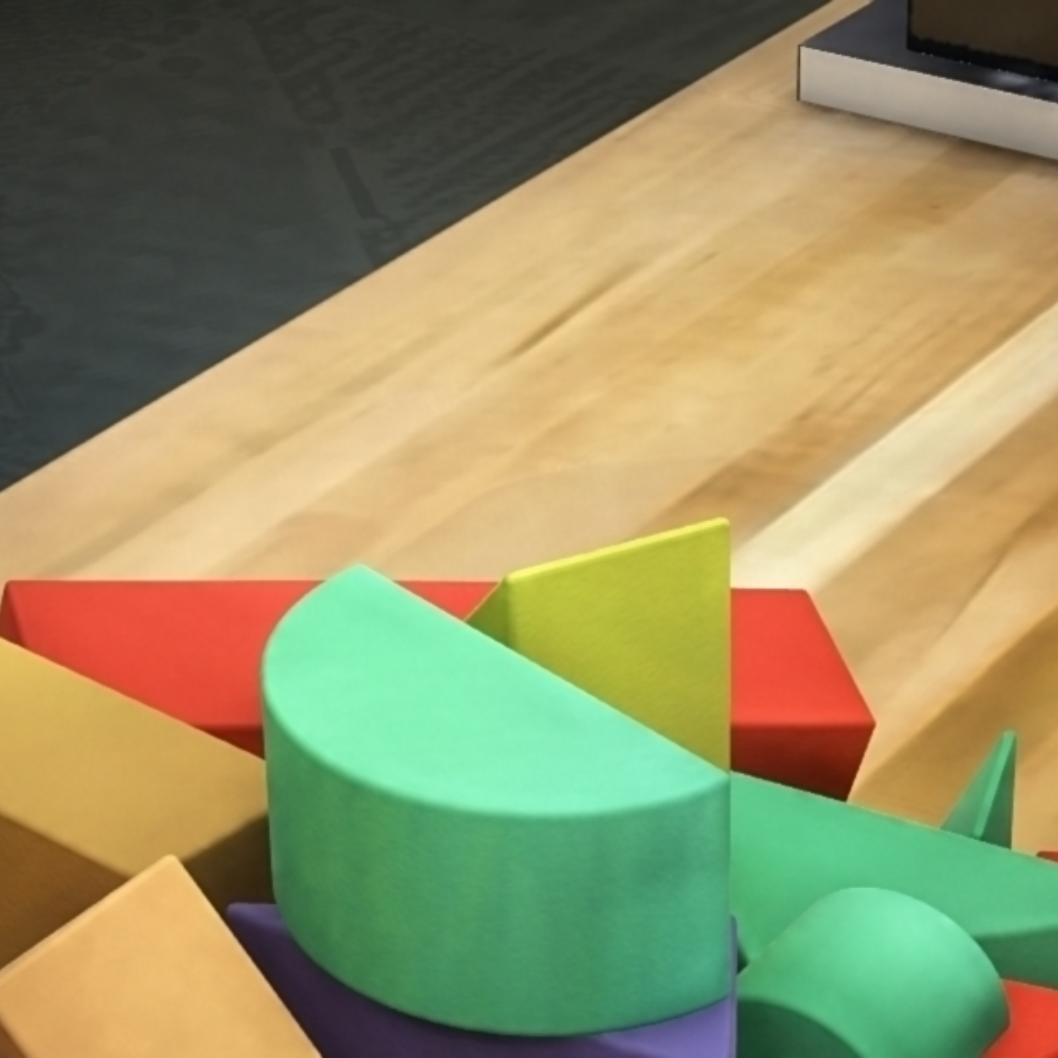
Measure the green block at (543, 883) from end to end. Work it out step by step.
Real size ≈ 7.2 cm
Opposite edges: (262, 723), (730, 990)
Apparent size = √((730 − 262)² + (990 − 723)²) = 539 px
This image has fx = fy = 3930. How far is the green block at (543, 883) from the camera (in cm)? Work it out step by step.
Distance from the camera = focal length × real size ÷ apparent size = 3930 × 7.2 ÷ 539 = 52.5 cm
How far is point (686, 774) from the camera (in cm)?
51.4
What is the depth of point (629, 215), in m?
1.150
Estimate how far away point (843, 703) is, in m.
0.698
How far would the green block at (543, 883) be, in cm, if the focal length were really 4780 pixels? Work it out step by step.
Distance from the camera = focal length × real size ÷ apparent size = 4780 × 7.2 ÷ 539 = 63.9 cm
